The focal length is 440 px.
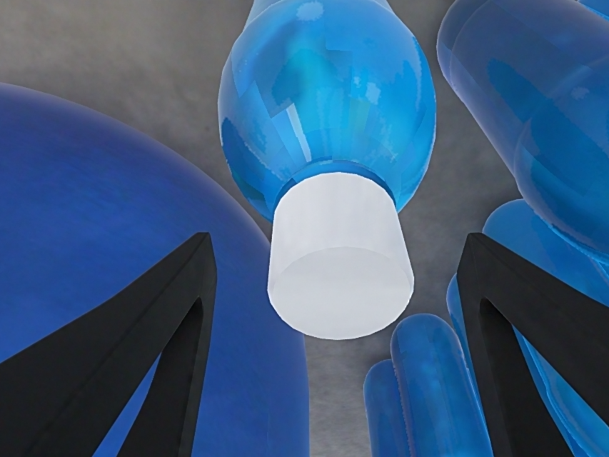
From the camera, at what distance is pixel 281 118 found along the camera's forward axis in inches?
4.45

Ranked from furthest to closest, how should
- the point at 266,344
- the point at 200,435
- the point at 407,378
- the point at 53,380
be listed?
the point at 407,378 > the point at 266,344 > the point at 200,435 > the point at 53,380

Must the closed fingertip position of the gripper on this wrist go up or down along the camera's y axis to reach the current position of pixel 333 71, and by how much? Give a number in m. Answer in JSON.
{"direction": "up", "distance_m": 0.046}

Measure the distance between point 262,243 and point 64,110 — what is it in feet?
0.541

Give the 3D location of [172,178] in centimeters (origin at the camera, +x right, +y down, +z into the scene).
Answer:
(-8.8, -3.4, 29.5)

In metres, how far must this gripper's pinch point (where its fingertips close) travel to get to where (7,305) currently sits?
0.147

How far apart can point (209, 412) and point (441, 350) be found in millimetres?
302

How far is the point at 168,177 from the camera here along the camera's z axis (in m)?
0.293

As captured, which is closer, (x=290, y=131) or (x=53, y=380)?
(x=53, y=380)

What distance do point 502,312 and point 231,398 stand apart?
18.2 cm

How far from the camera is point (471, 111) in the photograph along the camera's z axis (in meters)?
0.244

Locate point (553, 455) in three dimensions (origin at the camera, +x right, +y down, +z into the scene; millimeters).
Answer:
(45, 41, 78)

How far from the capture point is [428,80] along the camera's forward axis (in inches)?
5.27

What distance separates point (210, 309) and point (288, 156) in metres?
0.042

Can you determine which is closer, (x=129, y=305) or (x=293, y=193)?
(x=129, y=305)

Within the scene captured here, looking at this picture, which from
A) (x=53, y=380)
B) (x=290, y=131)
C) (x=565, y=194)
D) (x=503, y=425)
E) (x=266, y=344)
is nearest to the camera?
(x=53, y=380)

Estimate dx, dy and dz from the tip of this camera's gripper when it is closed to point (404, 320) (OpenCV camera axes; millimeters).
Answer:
(106, 98, 393)

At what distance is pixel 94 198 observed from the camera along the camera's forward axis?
0.238 m

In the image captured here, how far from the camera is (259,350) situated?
0.273m

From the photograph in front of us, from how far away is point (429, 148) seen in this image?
0.130 meters

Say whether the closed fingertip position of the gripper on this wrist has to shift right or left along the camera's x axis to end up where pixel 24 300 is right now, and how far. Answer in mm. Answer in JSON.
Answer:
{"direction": "left", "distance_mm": 122}

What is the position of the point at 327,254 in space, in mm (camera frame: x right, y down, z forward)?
(4, 5, 83)

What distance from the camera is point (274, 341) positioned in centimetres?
29.6

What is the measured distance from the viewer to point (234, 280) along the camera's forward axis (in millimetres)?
282

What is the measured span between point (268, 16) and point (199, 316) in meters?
0.095

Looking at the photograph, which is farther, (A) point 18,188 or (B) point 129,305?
(A) point 18,188
